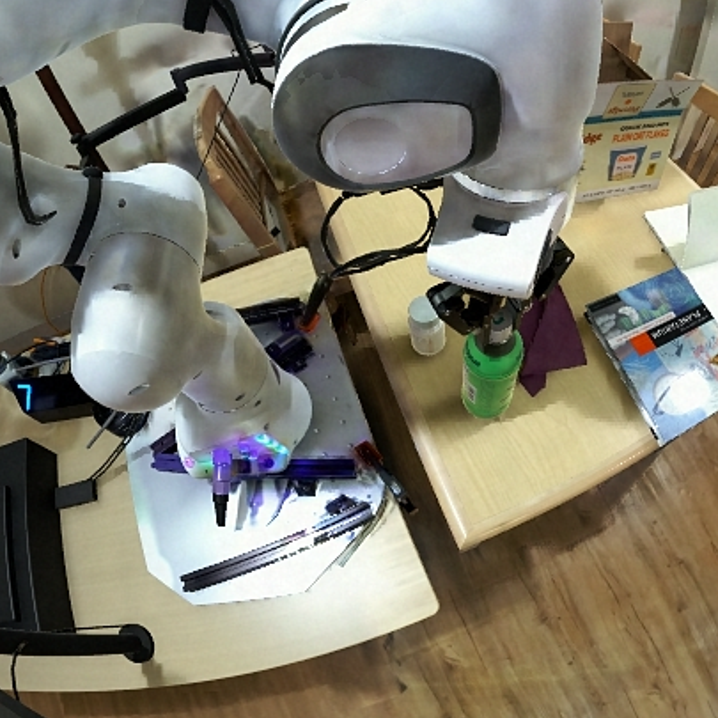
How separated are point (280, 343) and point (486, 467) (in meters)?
0.388

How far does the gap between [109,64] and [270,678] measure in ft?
6.102

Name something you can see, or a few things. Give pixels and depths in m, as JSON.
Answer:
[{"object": "blue book", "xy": [671, 348], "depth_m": 0.563}]

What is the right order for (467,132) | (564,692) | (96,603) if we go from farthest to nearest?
(564,692) > (96,603) > (467,132)

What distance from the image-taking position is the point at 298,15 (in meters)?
0.197

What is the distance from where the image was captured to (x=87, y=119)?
114.8 cm

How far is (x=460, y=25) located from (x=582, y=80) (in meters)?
0.068

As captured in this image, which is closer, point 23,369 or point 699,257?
point 699,257

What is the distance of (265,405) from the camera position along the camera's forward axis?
55.6cm

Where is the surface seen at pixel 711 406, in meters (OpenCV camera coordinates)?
(0.489, 0.091, 0.509)

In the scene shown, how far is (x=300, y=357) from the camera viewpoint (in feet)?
2.355

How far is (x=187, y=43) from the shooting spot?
3.441 feet

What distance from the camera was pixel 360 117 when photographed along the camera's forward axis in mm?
173

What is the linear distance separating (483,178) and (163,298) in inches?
9.70

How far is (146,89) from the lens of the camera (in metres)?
1.134

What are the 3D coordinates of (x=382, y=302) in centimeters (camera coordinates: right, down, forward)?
(3.7, -9.2, 73.5)

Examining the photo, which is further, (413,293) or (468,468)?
(413,293)

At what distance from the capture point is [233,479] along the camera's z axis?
66.8cm
